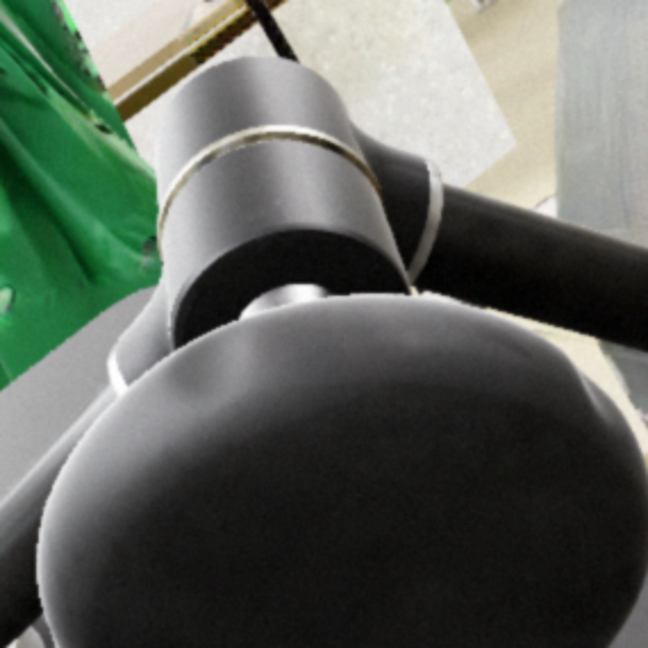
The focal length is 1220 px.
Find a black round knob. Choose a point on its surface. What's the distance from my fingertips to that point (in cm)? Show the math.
Where the fingertips would meet: at (241, 615), depth ≈ 13.5 cm
Black round knob: at (342, 442), depth ≈ 12.0 cm
Forward = object depth - fingertip depth = 12.0 - 13.5 = -1.5 cm
Right of the fingertips ≈ 1.0 cm
Down from the fingertips ≈ -2.0 cm
Total distance = √(forward² + right² + down²) = √((-1.5)² + 1.0² + (-2.0)²) = 2.7 cm
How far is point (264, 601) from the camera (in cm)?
13.3
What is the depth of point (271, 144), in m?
0.187
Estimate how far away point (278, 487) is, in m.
0.123
